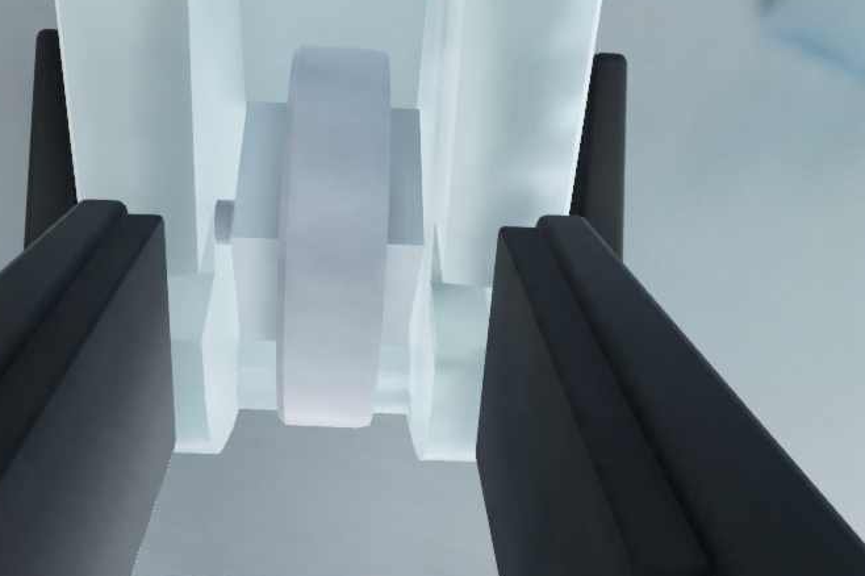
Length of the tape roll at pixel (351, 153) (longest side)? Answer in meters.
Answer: My estimate is 0.036 m.
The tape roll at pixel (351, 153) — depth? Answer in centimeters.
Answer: The camera is 7.7 cm from the tape roll at pixel (351, 153).
